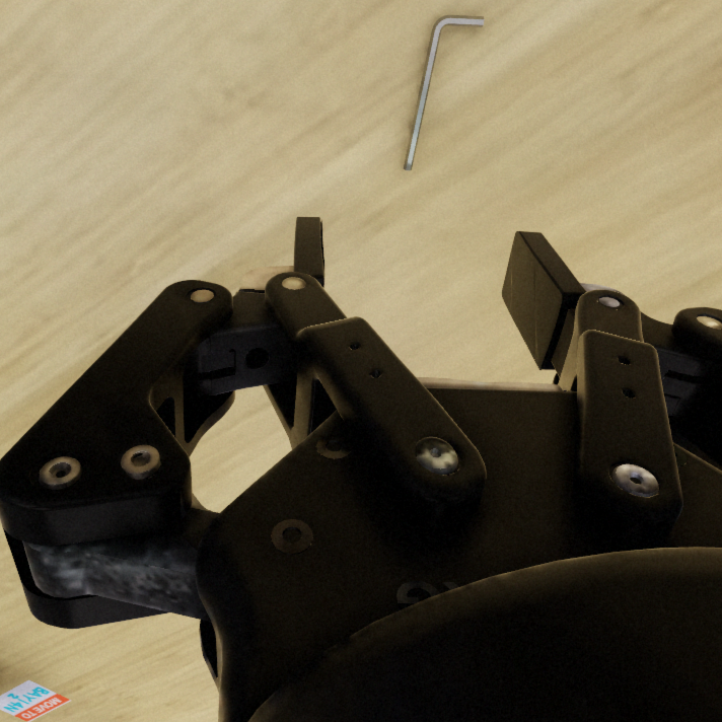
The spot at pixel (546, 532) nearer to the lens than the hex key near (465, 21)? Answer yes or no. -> Yes
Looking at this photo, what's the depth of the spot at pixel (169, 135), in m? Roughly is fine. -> 0.22 metres
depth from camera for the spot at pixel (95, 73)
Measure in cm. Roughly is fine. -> 20 centimetres
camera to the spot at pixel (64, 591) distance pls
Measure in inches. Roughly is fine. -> 3 inches
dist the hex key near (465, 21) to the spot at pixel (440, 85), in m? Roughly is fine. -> 0.02 metres
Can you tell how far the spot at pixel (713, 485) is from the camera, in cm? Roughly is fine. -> 9 centimetres
